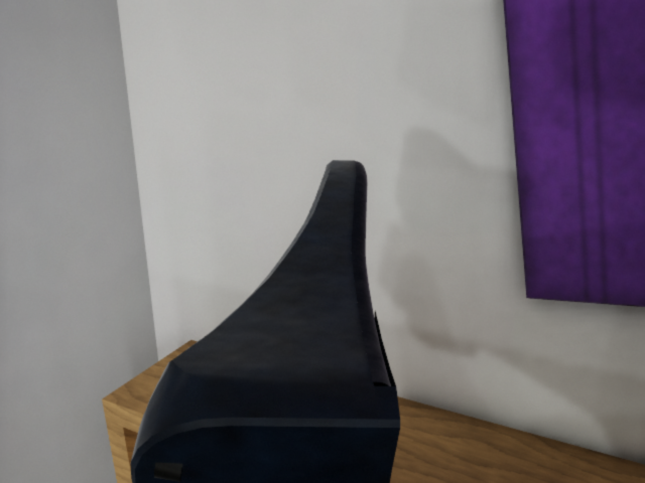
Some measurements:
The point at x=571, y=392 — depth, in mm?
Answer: 168 mm
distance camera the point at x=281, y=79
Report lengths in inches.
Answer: 7.2 in
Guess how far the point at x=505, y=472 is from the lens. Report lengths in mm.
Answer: 162 mm
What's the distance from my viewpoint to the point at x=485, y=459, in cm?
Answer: 16.7 cm
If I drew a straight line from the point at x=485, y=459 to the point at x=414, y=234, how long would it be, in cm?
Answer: 6.2 cm
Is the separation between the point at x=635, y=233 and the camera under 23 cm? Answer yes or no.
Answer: yes
